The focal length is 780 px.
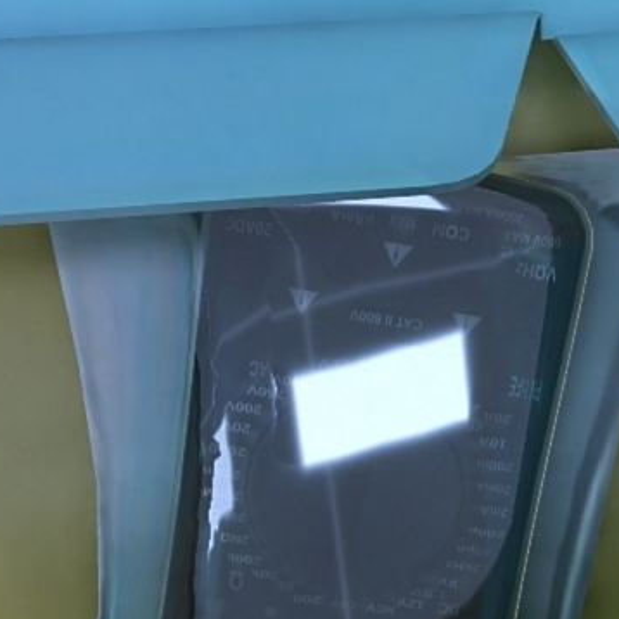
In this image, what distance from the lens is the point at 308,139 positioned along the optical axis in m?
0.105

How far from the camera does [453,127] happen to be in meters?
0.105

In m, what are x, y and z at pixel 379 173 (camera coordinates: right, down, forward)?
(0.009, -0.017, 0.099)

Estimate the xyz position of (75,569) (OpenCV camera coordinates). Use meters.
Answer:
(-0.057, 0.064, 0.198)

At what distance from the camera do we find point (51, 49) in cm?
12.8

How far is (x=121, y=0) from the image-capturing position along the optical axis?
130 millimetres

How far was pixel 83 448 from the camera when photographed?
191mm

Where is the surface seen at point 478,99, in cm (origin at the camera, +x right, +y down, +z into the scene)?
(2.4, -3.0, 11.0)

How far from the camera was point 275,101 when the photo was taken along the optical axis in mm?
113

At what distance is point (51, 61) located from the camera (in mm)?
125

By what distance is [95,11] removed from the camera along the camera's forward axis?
13.0 centimetres

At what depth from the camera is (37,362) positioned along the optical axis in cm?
18.8
